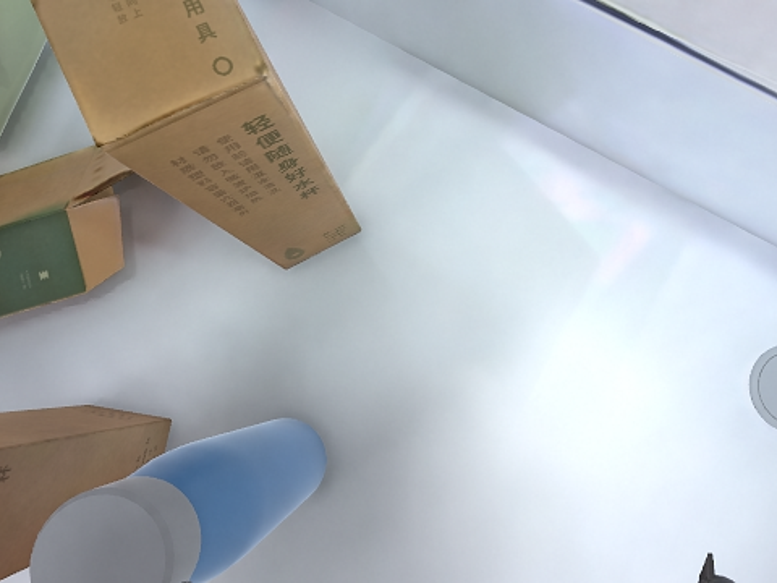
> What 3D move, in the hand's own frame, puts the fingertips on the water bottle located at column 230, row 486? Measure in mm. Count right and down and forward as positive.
[-86, 71, 98]
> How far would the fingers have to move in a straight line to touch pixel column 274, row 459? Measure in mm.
191
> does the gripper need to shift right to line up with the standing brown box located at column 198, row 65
No.
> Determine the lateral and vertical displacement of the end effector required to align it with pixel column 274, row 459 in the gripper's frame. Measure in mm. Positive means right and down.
[-85, 96]
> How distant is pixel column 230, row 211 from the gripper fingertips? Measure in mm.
214
